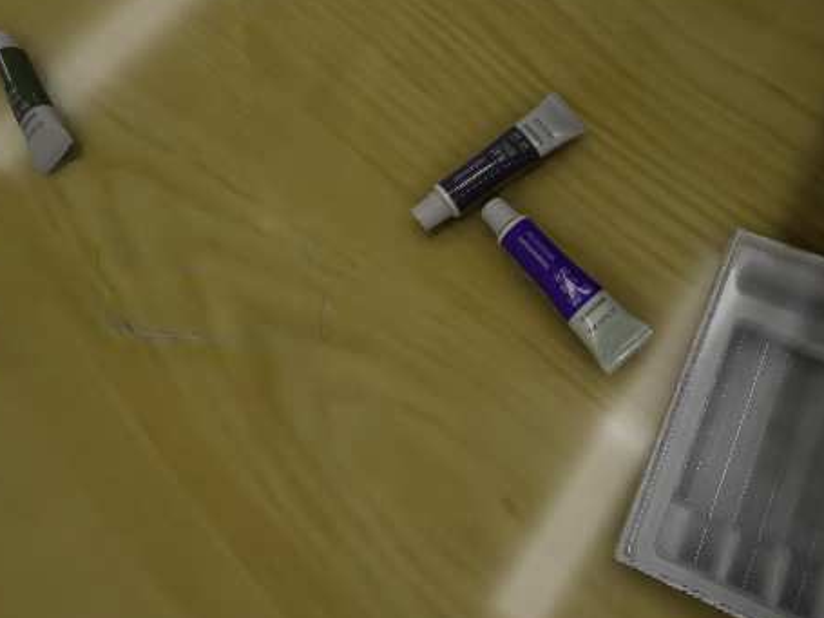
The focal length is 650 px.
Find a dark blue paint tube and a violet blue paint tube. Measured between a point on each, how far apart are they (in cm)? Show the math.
Dark blue paint tube: at (544, 136), depth ≈ 21.4 cm
Violet blue paint tube: at (562, 285), depth ≈ 19.4 cm
Offset in the image plane ≈ 4.8 cm
Depth offset = 21.4 - 19.4 = 2.0 cm
Total distance = √(offset in the image plane² + depth offset²) = √(4.8² + 2.0²) = 5.2 cm
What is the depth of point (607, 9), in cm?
23.5
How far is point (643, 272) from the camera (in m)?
0.20
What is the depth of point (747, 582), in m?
0.17
